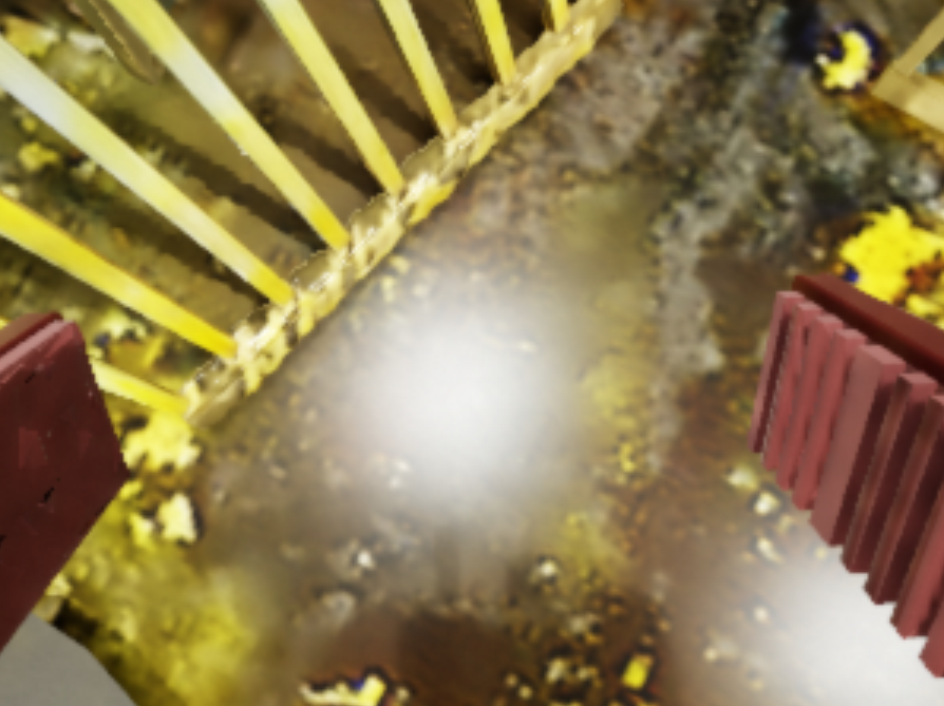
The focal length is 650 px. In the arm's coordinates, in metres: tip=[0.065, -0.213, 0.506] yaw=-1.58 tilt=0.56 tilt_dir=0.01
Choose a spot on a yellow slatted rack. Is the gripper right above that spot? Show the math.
Yellow slatted rack: pixel (356, 254)
Where the gripper would land: (461, 446)
Error right in the picture ≈ -0.069 m
Error up in the picture ≈ 0.144 m
Picture right, in the arm's axes = (cos(yaw), sin(yaw)) = (cos(-1.58), sin(-1.58)) = (-0.009, -1.000)
Picture up, in the arm's axes = (-sin(yaw), cos(yaw)) = (1.000, -0.009)
Move = error right × picture right + error up × picture up = -0.069 × (-0.009, -1.000) + 0.144 × (1.000, -0.009) = (0.145, 0.068) m
Target = tip + move = (0.065, -0.213) + (0.145, 0.068) = (0.210, -0.145) m
Length of the move = √(0.145² + 0.068²) = 0.160 m
Lined up (within 0.02 m)? 0.160 ≥ 0.02, so no
